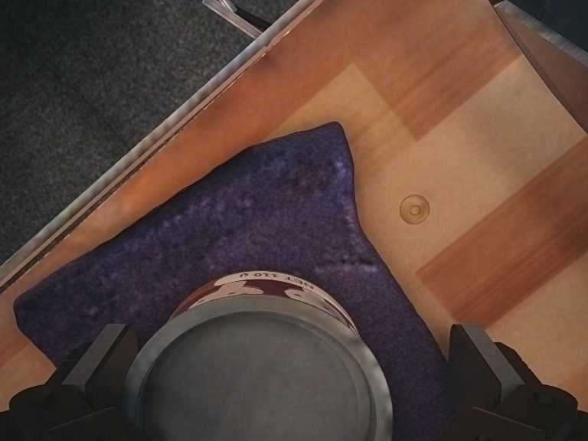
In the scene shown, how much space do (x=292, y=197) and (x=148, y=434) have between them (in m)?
0.07

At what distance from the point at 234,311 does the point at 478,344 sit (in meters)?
0.06

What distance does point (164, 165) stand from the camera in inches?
7.10

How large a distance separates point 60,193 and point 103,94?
12.4 centimetres

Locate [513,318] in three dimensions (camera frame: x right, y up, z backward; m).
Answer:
(0.067, -0.030, -0.191)

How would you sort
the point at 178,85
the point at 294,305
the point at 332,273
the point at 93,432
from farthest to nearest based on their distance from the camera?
the point at 178,85 → the point at 332,273 → the point at 294,305 → the point at 93,432

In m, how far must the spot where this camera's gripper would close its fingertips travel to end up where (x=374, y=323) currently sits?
0.02

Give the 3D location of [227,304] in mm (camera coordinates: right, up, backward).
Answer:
(-16, -20, -145)

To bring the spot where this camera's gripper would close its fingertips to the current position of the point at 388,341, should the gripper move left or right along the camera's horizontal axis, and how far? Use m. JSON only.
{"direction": "right", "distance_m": 0.028}

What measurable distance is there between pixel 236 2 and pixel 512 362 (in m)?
0.60

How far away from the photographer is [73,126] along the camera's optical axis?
0.70 meters

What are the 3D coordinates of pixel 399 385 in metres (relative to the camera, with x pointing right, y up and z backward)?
(0.031, -0.049, -0.184)

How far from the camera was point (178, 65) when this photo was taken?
0.68m

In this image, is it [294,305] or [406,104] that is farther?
[406,104]

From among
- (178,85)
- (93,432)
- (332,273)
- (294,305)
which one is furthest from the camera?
(178,85)

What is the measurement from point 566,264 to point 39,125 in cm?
63.8

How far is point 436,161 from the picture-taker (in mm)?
181

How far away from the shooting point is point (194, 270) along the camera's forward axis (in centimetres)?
17.5

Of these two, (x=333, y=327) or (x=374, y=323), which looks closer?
(x=333, y=327)

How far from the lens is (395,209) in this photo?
0.602ft

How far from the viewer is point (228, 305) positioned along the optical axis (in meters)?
0.14

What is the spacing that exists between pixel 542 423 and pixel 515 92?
3.86 inches

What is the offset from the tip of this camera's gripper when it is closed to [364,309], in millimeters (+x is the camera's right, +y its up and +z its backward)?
(20, 10, -3)

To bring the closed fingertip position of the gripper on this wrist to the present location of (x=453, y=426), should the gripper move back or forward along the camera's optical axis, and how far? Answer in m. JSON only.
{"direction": "back", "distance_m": 0.072}

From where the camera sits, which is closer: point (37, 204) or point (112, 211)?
point (112, 211)

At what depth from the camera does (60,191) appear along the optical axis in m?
0.71

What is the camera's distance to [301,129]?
0.18 metres
